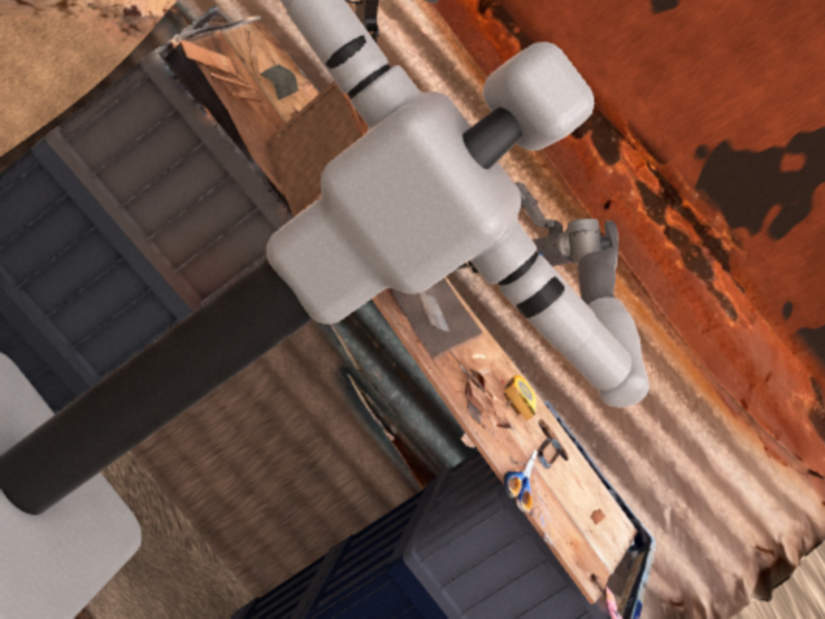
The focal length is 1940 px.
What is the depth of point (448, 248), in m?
3.069
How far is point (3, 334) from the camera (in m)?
3.754
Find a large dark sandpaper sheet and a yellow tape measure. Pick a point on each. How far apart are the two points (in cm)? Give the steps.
Large dark sandpaper sheet: at (458, 328), depth ≈ 382.7 cm
Yellow tape measure: at (518, 396), depth ≈ 379.4 cm
Offset in the image plane ≈ 17.8 cm
Depth offset = 382.7 − 379.4 = 3.3 cm
Total distance = √(offset in the image plane² + depth offset²) = √(17.8² + 3.3²) = 18.1 cm
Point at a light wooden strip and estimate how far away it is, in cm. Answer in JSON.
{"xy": [227, 67], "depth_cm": 364.8}
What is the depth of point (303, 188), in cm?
351.0
